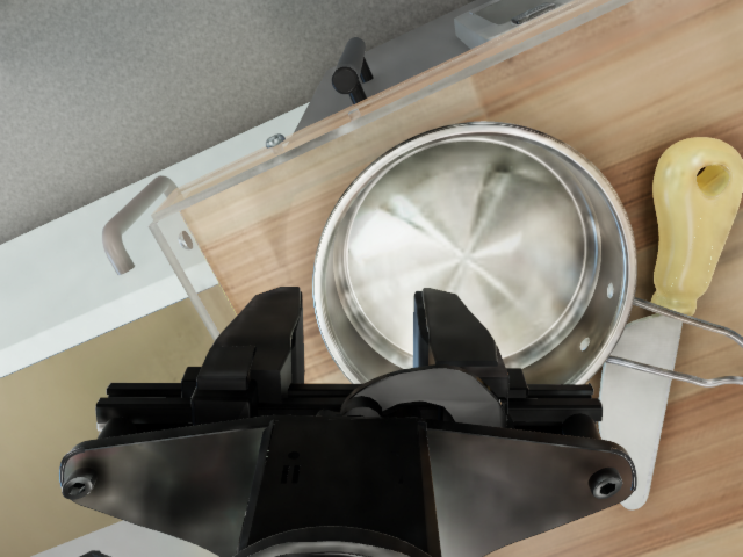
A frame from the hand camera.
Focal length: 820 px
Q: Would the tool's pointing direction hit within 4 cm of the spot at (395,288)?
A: yes
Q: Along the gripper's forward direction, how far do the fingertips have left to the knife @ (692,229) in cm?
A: approx. 5.0 cm
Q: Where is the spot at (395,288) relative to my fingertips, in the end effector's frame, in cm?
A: right by 1.2 cm / down by 1.7 cm / forward by 6.7 cm
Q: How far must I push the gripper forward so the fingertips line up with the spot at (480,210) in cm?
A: approx. 6.7 cm
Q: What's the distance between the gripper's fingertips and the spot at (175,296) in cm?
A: approx. 17.7 cm
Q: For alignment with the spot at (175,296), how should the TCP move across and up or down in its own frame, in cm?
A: left by 8.3 cm / down by 5.2 cm
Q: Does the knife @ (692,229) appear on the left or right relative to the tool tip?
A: right
